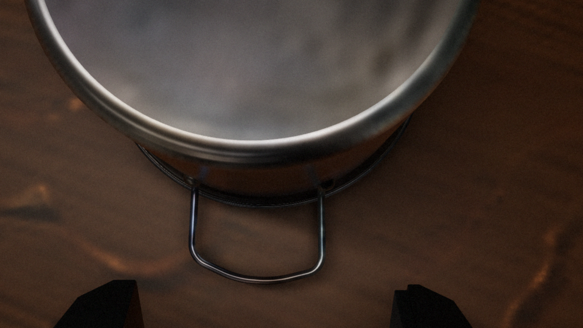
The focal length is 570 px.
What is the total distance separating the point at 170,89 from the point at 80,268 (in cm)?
8.4

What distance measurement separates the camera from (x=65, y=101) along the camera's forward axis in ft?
0.561

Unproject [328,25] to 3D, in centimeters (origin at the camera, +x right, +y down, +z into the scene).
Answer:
(0.7, -2.5, 10.4)

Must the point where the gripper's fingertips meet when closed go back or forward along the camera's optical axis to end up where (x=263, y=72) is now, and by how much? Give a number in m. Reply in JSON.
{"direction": "back", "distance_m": 0.019}

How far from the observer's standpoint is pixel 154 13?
0.104m

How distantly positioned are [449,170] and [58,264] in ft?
0.383

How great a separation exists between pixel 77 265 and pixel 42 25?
0.082m

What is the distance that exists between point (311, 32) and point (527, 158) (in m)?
0.096

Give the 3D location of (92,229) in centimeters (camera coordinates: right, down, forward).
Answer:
(-5.8, 1.9, 16.5)

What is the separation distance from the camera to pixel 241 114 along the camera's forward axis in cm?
10.2

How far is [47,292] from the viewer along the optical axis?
162 mm

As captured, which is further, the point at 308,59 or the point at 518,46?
the point at 518,46

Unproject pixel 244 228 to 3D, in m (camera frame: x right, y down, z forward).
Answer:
(-0.014, 0.019, 0.165)

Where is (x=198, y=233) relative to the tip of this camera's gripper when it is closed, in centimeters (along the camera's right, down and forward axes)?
(-2.2, -1.1, 4.3)

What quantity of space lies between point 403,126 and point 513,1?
2.13 inches

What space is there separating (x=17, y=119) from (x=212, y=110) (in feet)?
0.316

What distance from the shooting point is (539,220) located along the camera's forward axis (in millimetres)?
166

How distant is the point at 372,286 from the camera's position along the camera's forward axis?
0.163 metres

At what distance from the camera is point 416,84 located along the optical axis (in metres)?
0.103

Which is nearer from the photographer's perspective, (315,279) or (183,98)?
(183,98)

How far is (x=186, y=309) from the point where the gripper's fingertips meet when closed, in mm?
48

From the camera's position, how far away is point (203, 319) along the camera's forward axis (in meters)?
0.161

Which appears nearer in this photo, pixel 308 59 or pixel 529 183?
pixel 308 59

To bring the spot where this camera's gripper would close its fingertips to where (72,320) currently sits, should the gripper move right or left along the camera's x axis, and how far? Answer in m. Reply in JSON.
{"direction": "left", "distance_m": 0.035}

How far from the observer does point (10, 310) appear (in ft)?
0.530
